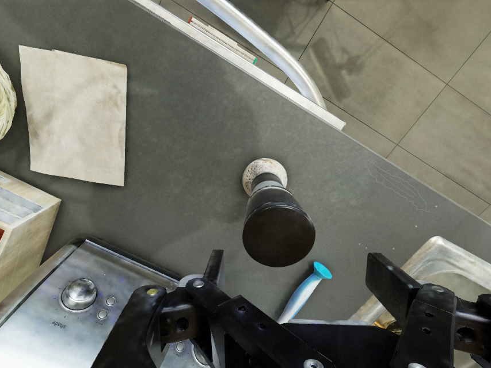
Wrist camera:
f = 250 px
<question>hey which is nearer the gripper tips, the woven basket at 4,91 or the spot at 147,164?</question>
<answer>the spot at 147,164</answer>
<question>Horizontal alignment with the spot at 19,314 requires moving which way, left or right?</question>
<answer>left</answer>
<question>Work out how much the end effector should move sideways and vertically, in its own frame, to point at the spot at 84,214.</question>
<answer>27.0 cm to the left, 2.9 cm down</answer>
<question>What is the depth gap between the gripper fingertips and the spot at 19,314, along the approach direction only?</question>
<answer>6.8 cm</answer>
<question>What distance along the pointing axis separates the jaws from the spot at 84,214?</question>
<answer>19.4 cm</answer>
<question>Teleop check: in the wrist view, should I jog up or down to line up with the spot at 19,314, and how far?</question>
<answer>10.1 cm down</answer>
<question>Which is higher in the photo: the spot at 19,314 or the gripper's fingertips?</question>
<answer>the gripper's fingertips</answer>
